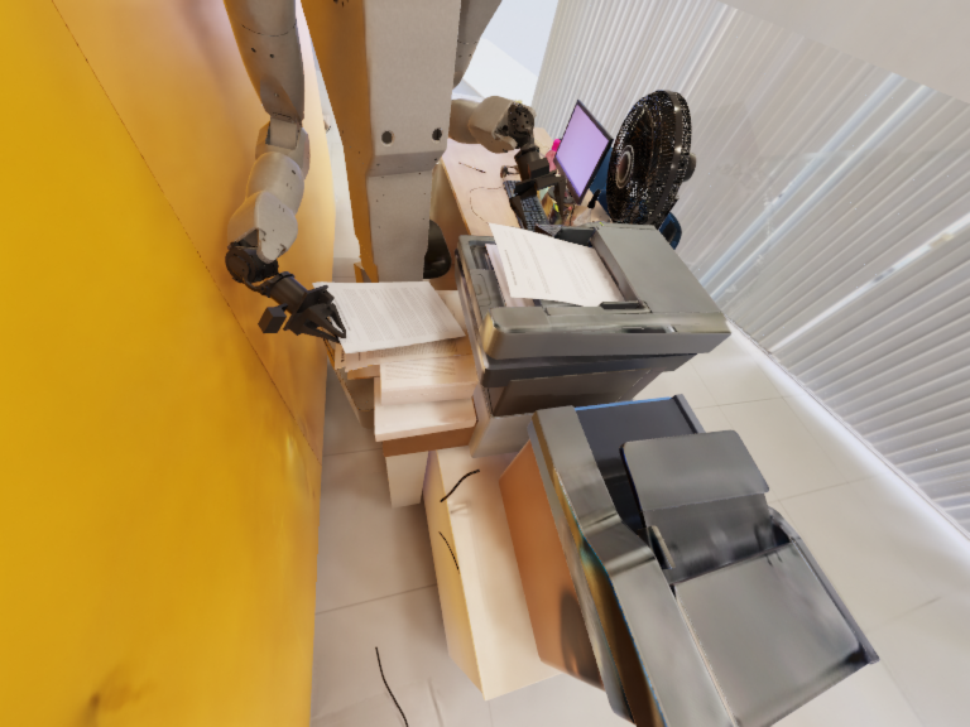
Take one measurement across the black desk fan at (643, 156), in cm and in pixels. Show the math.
True size ≈ 37.3 cm
Edge pixels: (611, 151), (695, 165)
Size in pixels = √((695 − 611)² + (165 − 151)²) = 85 px
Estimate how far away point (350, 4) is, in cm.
57.5
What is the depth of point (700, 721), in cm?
37.6
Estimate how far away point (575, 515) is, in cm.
52.6
